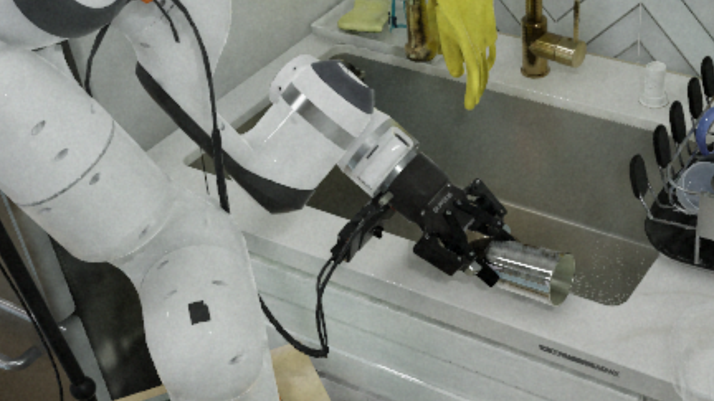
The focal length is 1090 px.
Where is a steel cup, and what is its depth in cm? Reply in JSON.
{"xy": [537, 266], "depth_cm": 126.3}
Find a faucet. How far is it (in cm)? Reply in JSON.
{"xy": [537, 51], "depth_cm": 170.2}
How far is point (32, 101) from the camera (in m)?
0.861
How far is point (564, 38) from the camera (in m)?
1.679
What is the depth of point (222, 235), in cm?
105.7
